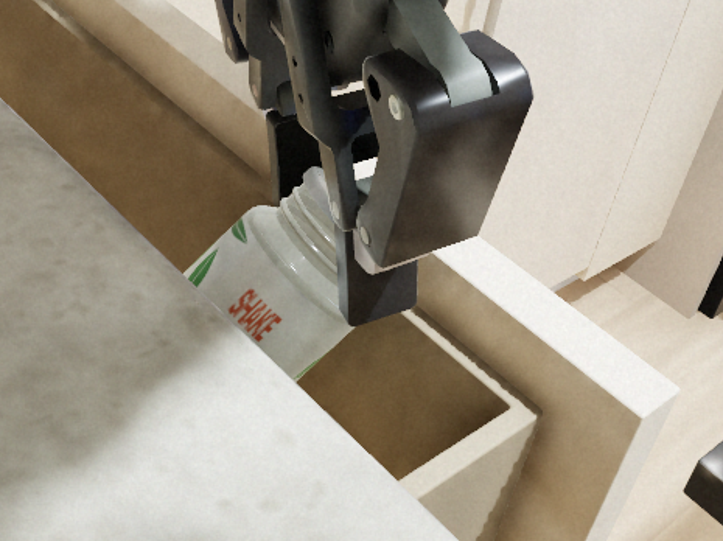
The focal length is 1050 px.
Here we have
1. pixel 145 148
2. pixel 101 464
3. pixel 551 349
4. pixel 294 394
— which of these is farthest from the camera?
pixel 145 148

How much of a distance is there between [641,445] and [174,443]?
0.478ft

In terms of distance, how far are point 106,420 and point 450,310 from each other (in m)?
0.141

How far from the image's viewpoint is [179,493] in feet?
0.608

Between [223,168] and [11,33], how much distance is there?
152 millimetres

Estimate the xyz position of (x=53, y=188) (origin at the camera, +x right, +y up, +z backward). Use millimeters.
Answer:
(-71, 19, -245)

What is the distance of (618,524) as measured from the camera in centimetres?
137.9

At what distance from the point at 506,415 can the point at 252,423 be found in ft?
0.370

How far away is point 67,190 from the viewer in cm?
24.5

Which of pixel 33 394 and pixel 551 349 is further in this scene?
pixel 551 349

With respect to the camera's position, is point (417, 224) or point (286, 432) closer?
point (286, 432)

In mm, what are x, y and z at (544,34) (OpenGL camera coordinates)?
(197, 254, -1114)

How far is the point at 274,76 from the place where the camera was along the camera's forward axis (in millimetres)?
285

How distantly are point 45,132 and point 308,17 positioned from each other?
0.880 feet

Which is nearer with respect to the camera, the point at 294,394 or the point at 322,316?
the point at 294,394

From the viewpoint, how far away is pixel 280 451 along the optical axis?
0.196 metres

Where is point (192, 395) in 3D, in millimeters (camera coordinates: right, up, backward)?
(-32, -24, -203)

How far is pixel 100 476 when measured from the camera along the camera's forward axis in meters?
0.186

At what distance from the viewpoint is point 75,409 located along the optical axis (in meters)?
0.196

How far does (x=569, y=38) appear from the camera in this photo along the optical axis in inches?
45.41

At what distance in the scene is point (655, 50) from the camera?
1.316 meters

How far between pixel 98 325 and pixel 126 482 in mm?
40

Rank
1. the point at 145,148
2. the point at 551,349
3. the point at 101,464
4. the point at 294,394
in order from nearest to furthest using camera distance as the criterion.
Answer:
the point at 101,464 < the point at 294,394 < the point at 551,349 < the point at 145,148
